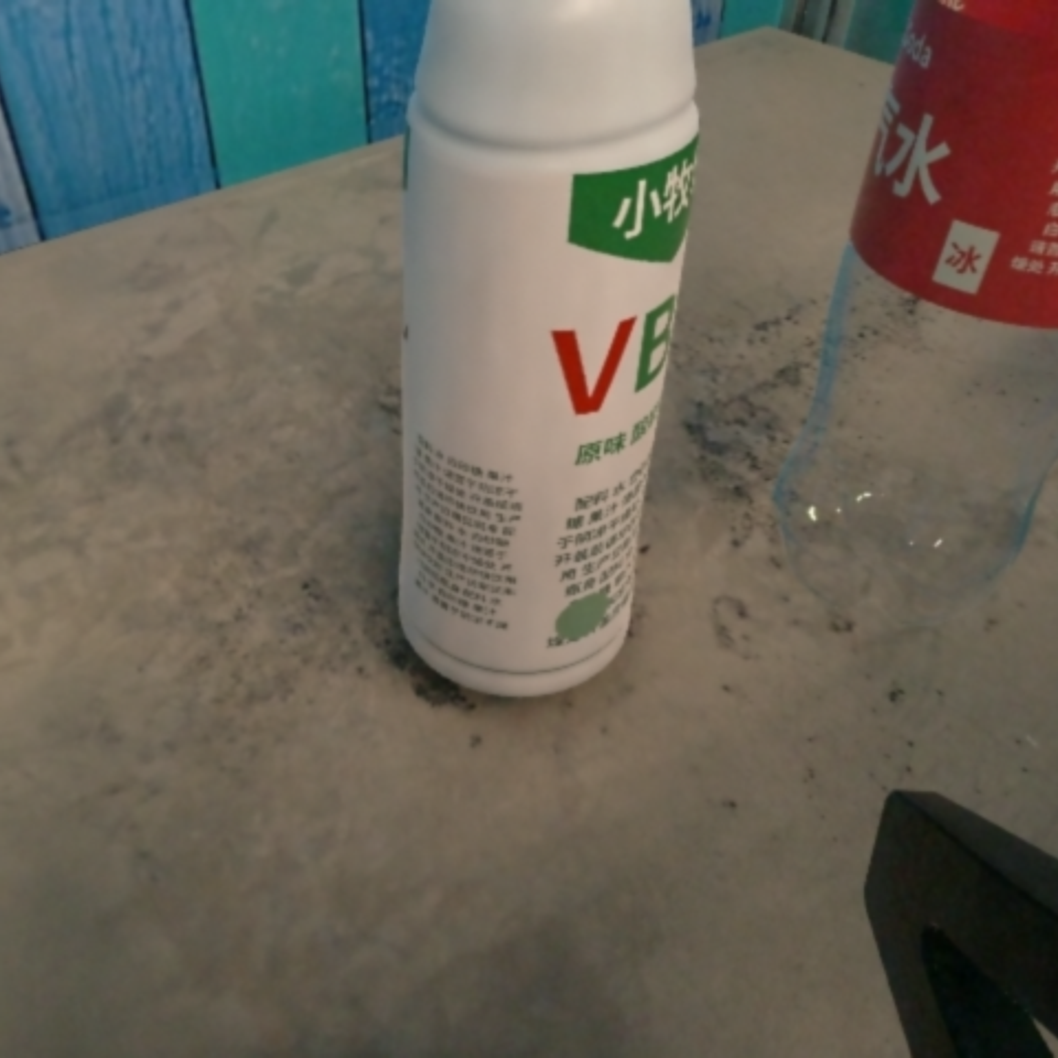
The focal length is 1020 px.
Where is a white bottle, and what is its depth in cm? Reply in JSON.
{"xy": [519, 210], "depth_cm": 17.8}
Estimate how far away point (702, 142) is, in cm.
54.7
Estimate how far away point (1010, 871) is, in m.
0.077
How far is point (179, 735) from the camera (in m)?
0.267
